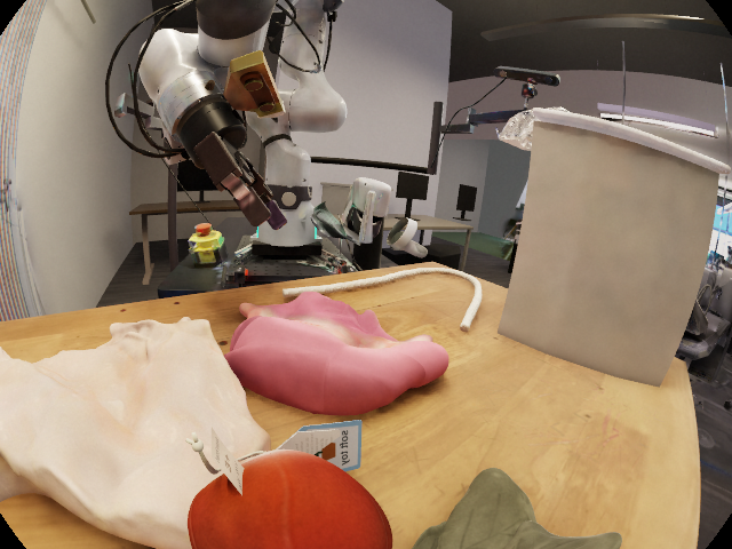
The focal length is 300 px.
The emergency stop button @ column 205, row 240 and the round red toy @ column 299, row 502: distance?
(1) 715 millimeters (2) 1438 millimeters
-> (1) 715 millimeters
Check: the container @ column 623, row 247 nearer than 400 millimeters to camera?
(1) Yes (2) No
-> (1) Yes
What's the additional depth of the white rope @ column 477, row 300 compared with the round red toy @ column 299, row 502?
(1) 42 millimeters (2) 86 millimeters (3) 175 millimeters (4) 357 millimeters
-> (4) 357 millimeters
I'd like the distance from the camera to the emergency stop button @ column 205, row 240.
(1) 662 millimeters (2) 1030 millimeters
-> (1) 662 millimeters
Does the point at column 593, row 138 appear closer to the camera than the point at column 175, row 468 in this picture?
(1) No (2) Yes
-> (1) No
In this picture, how far from the camera is the pink shirt @ column 352, row 378?
(1) 199 millimeters (2) 104 millimeters
-> (1) 199 millimeters
